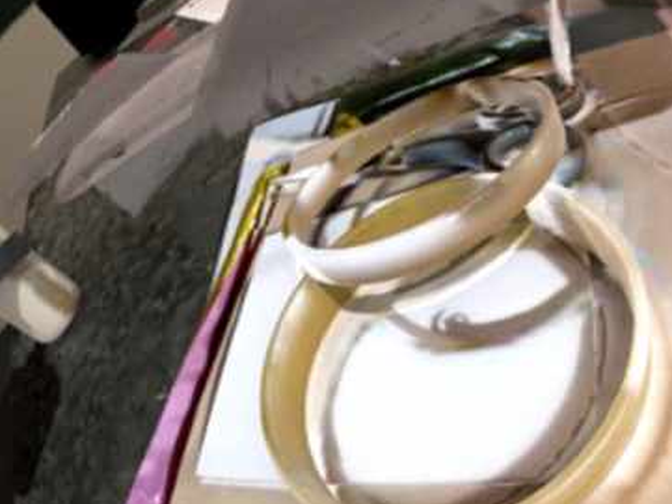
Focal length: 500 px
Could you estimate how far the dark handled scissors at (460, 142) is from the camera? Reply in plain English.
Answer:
Its depth is about 16.5 centimetres.
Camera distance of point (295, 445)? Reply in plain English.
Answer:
Somewhere near 12.4 centimetres.
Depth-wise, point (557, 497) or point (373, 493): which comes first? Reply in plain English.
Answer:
Should be point (557, 497).
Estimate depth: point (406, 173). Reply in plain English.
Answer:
Point (406, 173) sits about 18.9 centimetres away.
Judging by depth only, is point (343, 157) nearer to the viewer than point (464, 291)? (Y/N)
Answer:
N
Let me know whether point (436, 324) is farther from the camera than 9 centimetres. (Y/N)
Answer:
Y
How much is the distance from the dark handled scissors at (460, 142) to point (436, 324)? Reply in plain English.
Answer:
My estimate is 6.7 centimetres.
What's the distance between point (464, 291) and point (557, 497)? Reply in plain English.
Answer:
roughly 7.1 centimetres
